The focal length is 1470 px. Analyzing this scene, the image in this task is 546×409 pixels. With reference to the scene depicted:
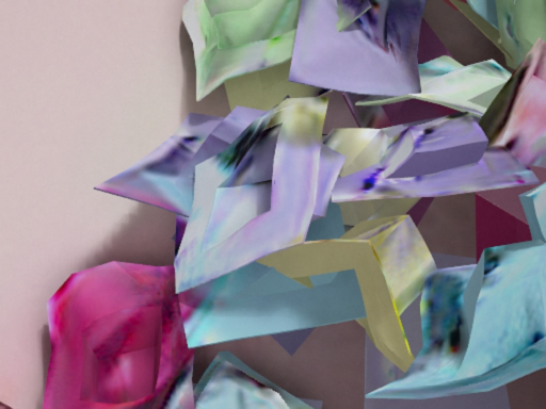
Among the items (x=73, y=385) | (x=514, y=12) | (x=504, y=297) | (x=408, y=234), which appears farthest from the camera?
(x=514, y=12)

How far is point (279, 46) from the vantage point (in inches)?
16.86

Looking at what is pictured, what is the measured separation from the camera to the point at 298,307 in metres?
0.393

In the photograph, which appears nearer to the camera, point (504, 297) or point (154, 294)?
point (504, 297)

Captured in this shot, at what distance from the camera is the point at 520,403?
1.395 feet

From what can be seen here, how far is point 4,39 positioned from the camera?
0.457m

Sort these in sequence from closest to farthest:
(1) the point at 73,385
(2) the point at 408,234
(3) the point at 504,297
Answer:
(3) the point at 504,297, (2) the point at 408,234, (1) the point at 73,385

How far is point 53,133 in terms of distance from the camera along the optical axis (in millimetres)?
448

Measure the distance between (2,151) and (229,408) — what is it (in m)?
0.111

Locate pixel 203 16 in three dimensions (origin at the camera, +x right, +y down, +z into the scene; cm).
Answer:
(-2.1, -5.7, 44.3)

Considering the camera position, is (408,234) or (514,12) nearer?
(408,234)

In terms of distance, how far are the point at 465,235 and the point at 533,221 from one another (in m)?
0.092

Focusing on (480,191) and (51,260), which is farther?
(51,260)

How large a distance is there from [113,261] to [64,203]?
0.100 ft

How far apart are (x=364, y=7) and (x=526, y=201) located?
0.098 metres

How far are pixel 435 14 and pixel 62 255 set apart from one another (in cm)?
13.9

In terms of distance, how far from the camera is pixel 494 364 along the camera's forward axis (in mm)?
341

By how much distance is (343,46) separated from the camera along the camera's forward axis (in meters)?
0.423

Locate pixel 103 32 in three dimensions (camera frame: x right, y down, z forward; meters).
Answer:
(-0.053, -0.054, 0.459)

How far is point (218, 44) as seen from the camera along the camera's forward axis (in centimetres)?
44.7

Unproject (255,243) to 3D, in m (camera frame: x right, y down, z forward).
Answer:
(-0.005, 0.010, 0.381)

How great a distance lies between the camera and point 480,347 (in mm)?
343

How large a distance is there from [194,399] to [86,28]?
12.4 cm
